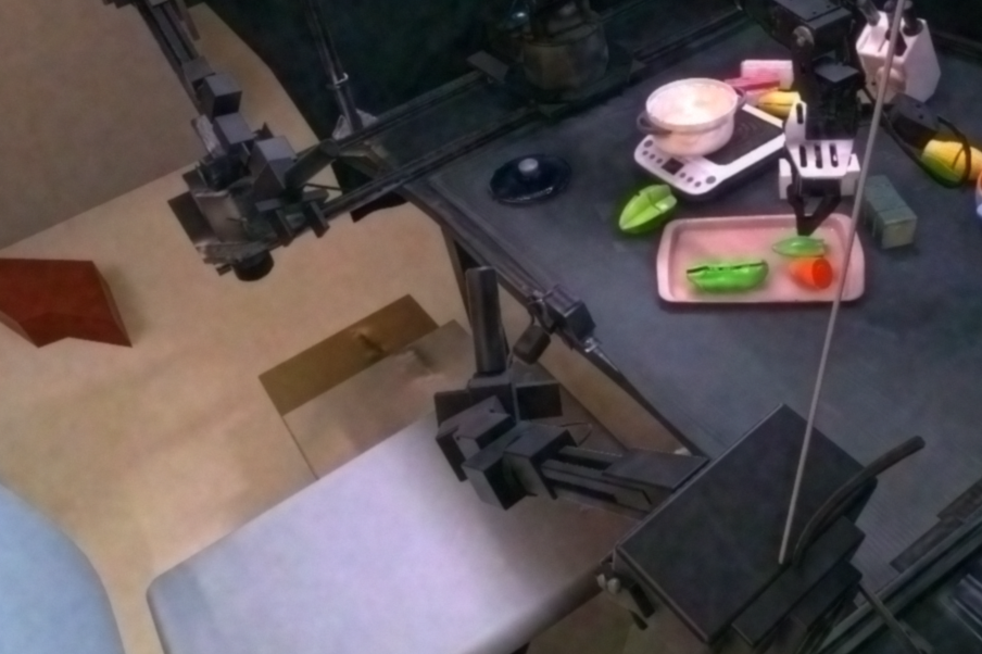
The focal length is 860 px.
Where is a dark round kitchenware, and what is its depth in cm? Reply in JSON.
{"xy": [541, 178], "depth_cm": 117.5}
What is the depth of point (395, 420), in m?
1.457
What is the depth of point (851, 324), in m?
0.900
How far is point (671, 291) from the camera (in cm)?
97.7
